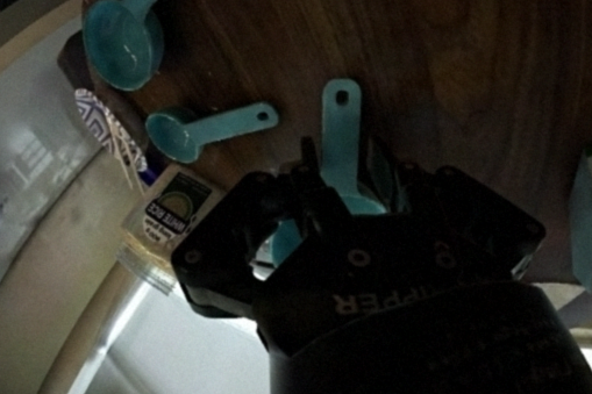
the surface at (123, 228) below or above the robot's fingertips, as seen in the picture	below
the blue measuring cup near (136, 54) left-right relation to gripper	left
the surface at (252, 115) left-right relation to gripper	left
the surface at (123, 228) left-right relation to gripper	left
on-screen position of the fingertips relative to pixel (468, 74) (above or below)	below
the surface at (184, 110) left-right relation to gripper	left
